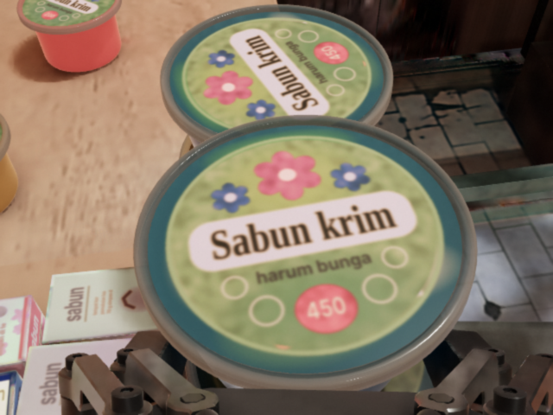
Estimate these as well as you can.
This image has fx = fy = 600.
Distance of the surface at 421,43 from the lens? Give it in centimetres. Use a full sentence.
In camera coordinates, the surface at 421,43 has a depth of 188.7 centimetres.

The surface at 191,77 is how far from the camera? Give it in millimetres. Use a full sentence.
From where the picture was taken, the surface at 191,77 is about 290 millimetres away.

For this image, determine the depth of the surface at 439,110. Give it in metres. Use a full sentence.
The surface at 439,110 is at a depth of 1.770 metres.

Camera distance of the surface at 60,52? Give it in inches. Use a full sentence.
Seen from the camera, the surface at 60,52 lies at a depth of 22.5 inches.

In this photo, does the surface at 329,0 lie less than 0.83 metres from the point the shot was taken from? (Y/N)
N.

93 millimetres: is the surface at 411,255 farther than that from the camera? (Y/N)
Y.

